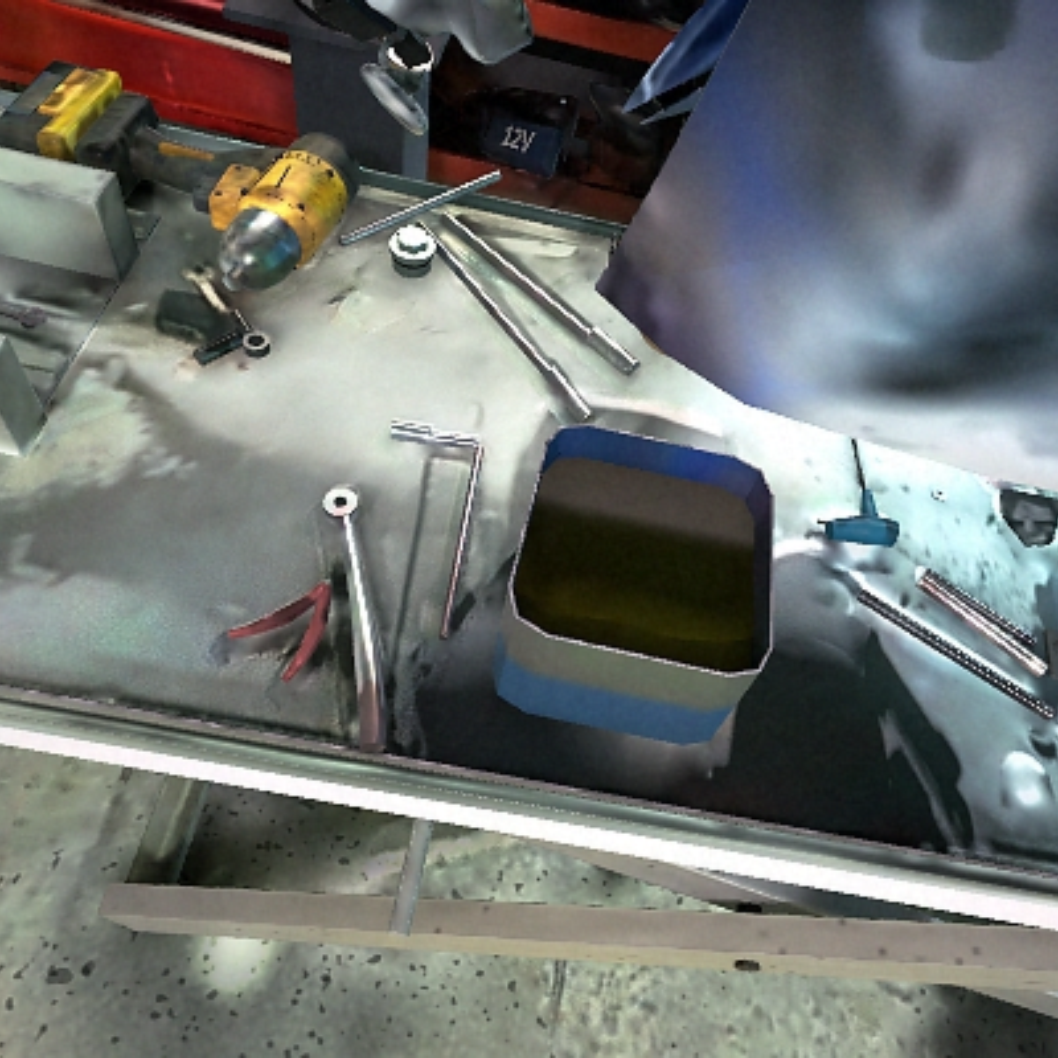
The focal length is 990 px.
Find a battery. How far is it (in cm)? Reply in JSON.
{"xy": [546, 128], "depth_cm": 185.6}
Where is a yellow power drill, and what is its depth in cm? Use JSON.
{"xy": [273, 231], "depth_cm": 78.9}
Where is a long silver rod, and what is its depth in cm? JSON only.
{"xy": [596, 339], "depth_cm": 84.9}
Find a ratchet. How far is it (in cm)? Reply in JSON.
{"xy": [347, 506], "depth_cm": 71.6}
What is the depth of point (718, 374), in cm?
48.9
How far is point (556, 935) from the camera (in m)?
0.994
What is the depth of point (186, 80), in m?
1.789
